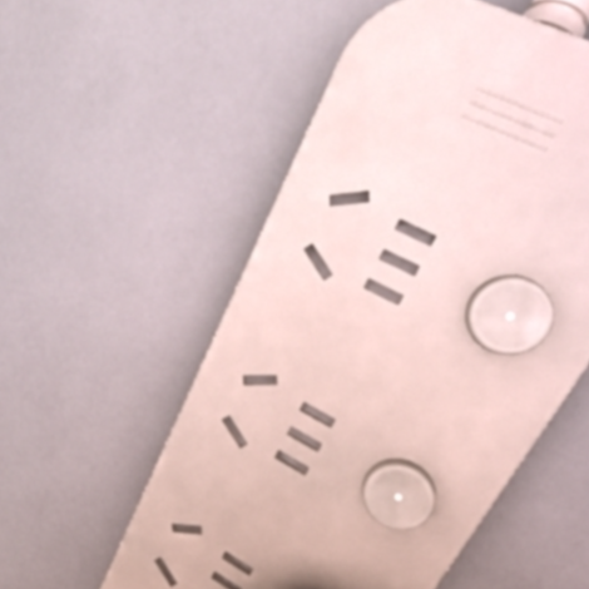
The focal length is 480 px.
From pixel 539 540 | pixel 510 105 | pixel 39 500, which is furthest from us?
pixel 39 500

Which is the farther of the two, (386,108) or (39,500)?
(39,500)

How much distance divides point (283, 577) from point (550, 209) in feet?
0.310

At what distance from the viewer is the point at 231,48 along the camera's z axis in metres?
0.131

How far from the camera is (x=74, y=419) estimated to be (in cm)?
15.0

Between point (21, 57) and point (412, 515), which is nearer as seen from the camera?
point (412, 515)

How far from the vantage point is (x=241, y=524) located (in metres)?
0.107

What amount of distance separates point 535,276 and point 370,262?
30mm

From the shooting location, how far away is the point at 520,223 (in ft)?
0.298

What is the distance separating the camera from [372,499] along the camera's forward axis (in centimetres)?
9.8

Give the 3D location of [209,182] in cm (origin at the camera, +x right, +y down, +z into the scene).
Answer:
(-2.4, -3.1, 13.5)

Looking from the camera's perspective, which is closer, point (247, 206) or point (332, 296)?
point (332, 296)

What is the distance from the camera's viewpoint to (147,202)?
0.139 m

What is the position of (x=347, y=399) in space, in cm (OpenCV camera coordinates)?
(1.1, 2.2, 10.0)

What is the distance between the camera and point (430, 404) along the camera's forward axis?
0.316 ft

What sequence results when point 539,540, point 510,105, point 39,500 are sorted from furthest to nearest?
point 39,500 > point 539,540 > point 510,105

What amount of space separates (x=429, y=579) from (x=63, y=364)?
0.395 feet

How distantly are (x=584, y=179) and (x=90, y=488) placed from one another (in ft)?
0.518

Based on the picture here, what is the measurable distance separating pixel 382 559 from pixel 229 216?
9.4 centimetres

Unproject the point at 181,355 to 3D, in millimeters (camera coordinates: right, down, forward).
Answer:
(-34, 18, 141)

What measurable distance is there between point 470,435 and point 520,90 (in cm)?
6.4

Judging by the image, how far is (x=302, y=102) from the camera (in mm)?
129

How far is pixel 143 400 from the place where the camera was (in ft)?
0.475
